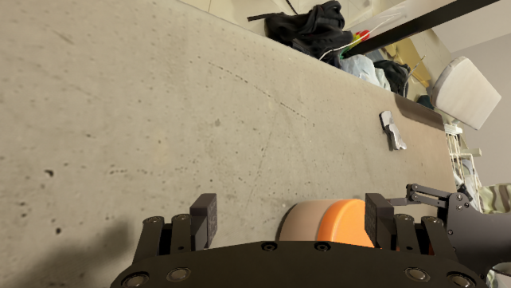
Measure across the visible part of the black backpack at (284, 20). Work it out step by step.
True size ≈ 52.6 cm
Edge pixels: (247, 17), (344, 26)
Size in pixels = √((344 − 247)² + (26 − 17)²) = 97 px
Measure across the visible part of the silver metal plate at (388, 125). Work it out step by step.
True size ≈ 6.4 cm
Edge pixels: (382, 111), (399, 149)
Size in pixels = √((399 − 382)² + (149 − 111)²) = 42 px
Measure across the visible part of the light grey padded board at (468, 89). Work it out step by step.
True size ≈ 9.2 cm
Edge pixels: (449, 115), (481, 73)
Size in pixels = √((481 − 449)² + (115 − 73)²) = 53 px
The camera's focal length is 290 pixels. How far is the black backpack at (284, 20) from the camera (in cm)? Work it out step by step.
Depth = focal length × true size ÷ size in pixels = 290 × 52.6 ÷ 97 = 157.3 cm
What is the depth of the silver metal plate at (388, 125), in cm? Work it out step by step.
Depth = focal length × true size ÷ size in pixels = 290 × 6.4 ÷ 42 = 44.2 cm
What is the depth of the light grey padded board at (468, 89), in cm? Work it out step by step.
Depth = focal length × true size ÷ size in pixels = 290 × 9.2 ÷ 53 = 50.3 cm
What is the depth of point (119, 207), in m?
0.18
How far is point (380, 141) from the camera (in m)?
0.45
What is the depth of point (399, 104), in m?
0.53
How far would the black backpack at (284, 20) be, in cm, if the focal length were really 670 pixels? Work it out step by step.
Depth = focal length × true size ÷ size in pixels = 670 × 52.6 ÷ 97 = 363.3 cm
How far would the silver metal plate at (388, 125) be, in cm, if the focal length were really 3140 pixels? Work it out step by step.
Depth = focal length × true size ÷ size in pixels = 3140 × 6.4 ÷ 42 = 478.5 cm
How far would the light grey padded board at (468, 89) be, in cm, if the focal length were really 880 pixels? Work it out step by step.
Depth = focal length × true size ÷ size in pixels = 880 × 9.2 ÷ 53 = 152.8 cm
